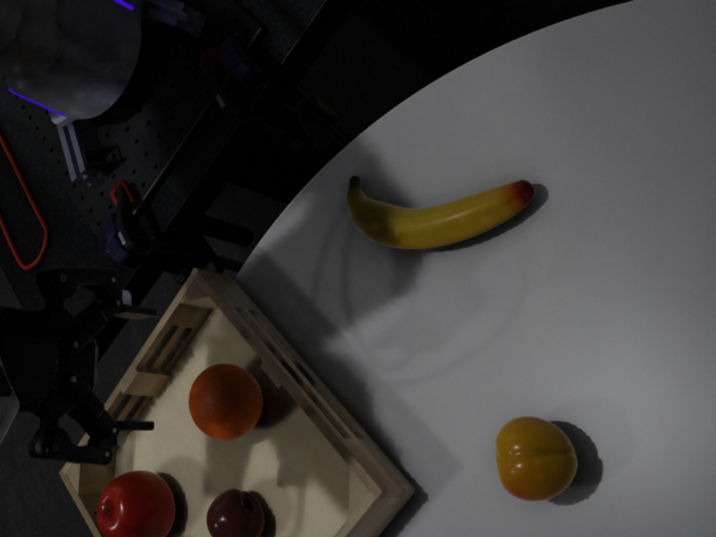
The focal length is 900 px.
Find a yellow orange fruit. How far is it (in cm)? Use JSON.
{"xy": [532, 472], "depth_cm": 63.7}
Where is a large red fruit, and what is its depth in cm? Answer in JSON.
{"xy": [121, 506], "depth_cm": 87.3}
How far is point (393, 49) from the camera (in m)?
1.775
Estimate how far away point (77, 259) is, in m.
1.086
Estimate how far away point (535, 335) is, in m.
0.713
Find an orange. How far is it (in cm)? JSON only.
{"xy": [230, 407], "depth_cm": 82.0}
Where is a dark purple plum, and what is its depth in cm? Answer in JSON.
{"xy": [226, 511], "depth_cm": 81.9}
